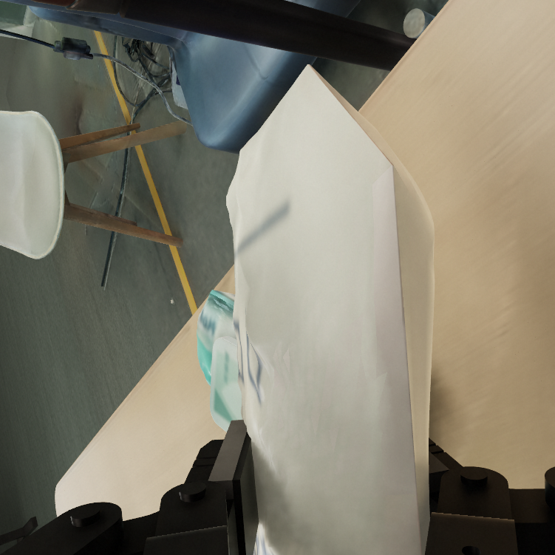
Report the depth value at pixel (x=255, y=240). Tell me briefly.
Answer:
It's about 4.6 inches away.
What's the distance from my viewpoint to pixel (x=61, y=538)? Tell me briefly.
Answer:
About 3.9 inches from the camera.
If you measured straight from pixel (x=61, y=538) to the white bag at pixel (x=321, y=435) with a ruler, what would you get? Tell me briefly.
Answer:
It comes to 1.8 inches.
